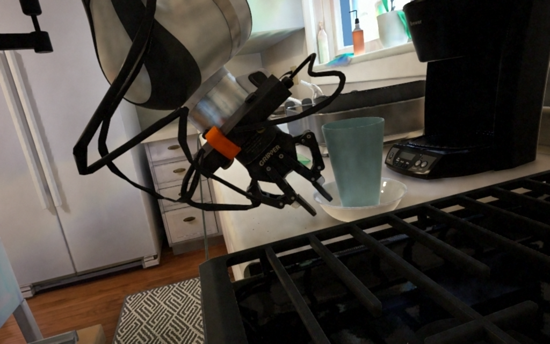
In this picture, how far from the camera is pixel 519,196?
40.1 cm
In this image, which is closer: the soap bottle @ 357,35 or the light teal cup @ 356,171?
The light teal cup
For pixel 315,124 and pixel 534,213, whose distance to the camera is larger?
Pixel 315,124
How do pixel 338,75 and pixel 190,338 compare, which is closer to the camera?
Pixel 338,75
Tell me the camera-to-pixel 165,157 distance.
229.1 cm
